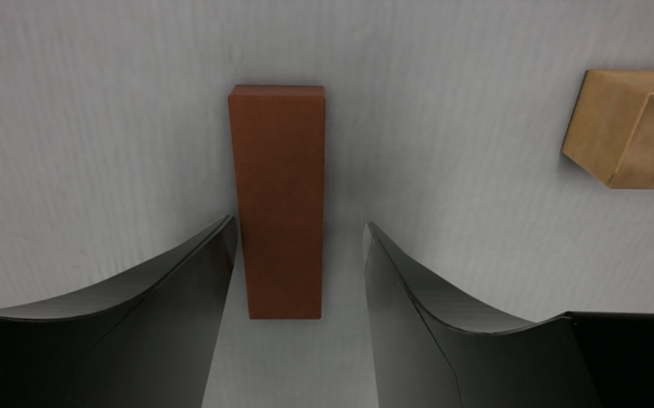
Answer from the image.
How far into the scene is the spot at column 545, row 228, counting from the camera, in centimeters?
16.6
What's the horizontal offset of the spot at column 545, row 228 from the tool tip in this view, in centimeters?
right by 9.7
How far forward is the spot at column 520, row 99, measured from the fingertips along where the gripper points, in centimeters?
3.0
Would a move to the left bring the gripper in line with the spot at column 364, row 89?
no
